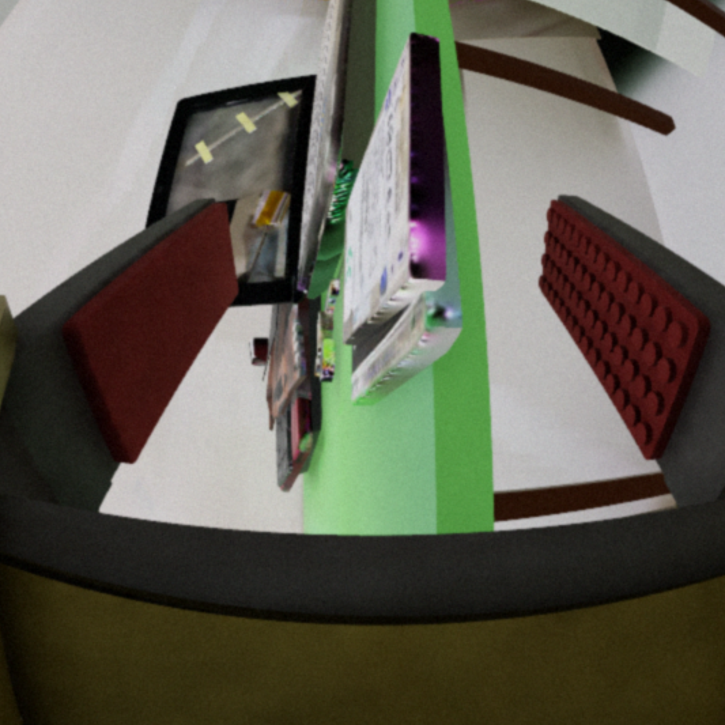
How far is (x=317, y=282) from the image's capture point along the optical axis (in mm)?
336

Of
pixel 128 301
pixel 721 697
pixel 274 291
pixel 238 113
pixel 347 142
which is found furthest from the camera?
pixel 238 113

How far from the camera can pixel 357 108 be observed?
0.21 metres

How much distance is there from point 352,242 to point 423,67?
77 mm

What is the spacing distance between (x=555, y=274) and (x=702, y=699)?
84 mm

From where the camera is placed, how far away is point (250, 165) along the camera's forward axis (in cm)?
42.3

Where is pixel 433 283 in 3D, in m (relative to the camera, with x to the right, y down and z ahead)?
(0.015, -0.016, 0.095)

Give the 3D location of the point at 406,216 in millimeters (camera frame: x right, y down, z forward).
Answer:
(9, -31, 97)

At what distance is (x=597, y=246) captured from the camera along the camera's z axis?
67 mm

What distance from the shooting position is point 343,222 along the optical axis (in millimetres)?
254

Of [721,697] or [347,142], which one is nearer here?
[721,697]

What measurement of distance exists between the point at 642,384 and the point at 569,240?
3.5 cm

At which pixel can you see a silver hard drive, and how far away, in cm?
(382, 298), 11.6 cm

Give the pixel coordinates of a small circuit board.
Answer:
(329, 347)

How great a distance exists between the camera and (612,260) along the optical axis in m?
0.06

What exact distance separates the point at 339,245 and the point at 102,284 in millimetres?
241

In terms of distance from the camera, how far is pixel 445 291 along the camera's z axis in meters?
0.10

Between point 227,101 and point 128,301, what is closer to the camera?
point 128,301

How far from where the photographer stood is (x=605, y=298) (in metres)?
0.06
